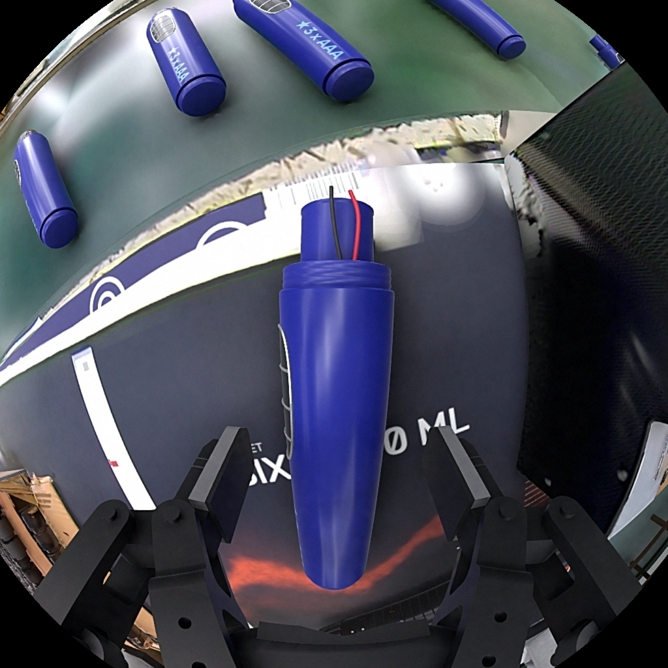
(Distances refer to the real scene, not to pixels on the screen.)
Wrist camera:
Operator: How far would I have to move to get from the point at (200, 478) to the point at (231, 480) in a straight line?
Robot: 0.4 inches
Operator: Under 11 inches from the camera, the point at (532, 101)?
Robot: yes
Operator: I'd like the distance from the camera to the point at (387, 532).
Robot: 4.9 inches
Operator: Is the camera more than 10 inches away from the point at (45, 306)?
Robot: no
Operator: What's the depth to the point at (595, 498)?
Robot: 2.3 inches
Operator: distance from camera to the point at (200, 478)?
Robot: 2.5 inches
